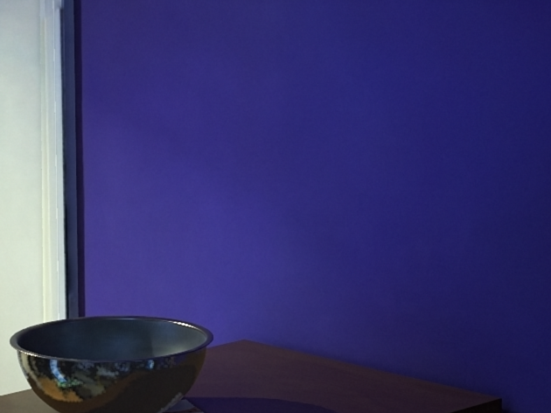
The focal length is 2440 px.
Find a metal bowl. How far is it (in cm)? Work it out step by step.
Location: (93, 369)
Edge pixels: (22, 369), (200, 369)
Apparent span = 200 - 22 = 178 px
True span ~ 17.0 cm
Depth = focal length * true span / apparent span = 2440 * 17.0 / 178 = 233.0 cm
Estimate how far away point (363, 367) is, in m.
2.581
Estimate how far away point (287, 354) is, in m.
2.632
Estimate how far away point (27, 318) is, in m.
2.986
